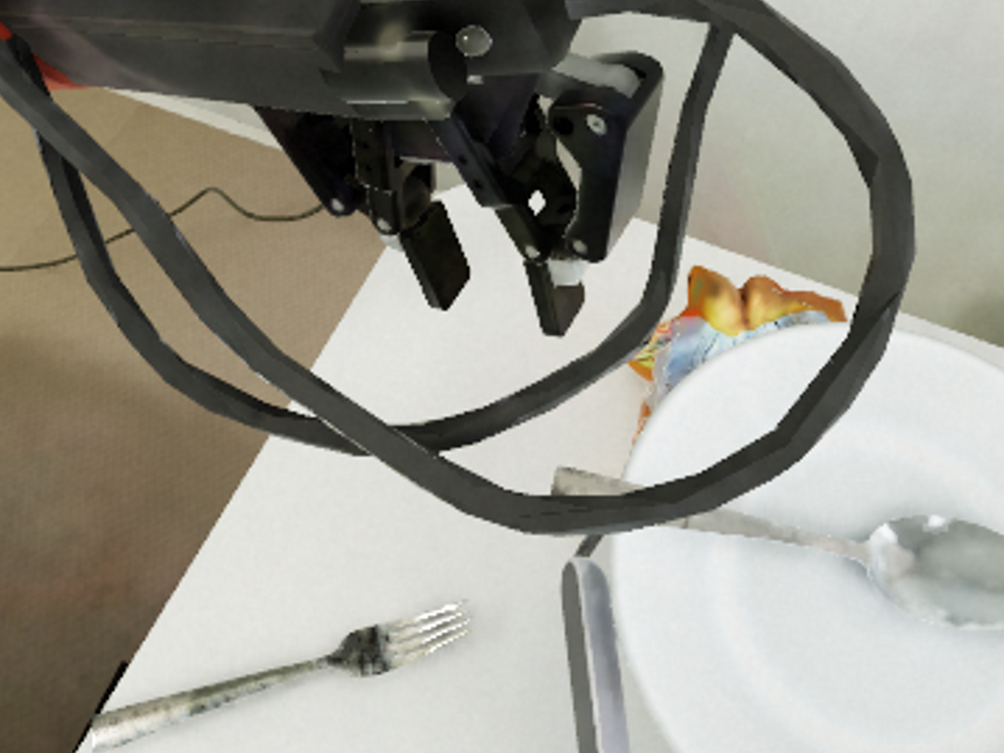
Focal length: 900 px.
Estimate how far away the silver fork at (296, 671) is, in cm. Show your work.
Actual size ≈ 19.7 cm
Endpoints: (92, 728), (460, 626)
Size in pixels = sqrt((460 - 92)^2 + (728 - 626)^2) = 382 px
Distance from the camera = focal length * actual size / size in pixels = 900 * 19.7 / 382 = 46.4 cm
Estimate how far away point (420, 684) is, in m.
0.479
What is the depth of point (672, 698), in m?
0.269
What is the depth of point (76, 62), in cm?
16.4
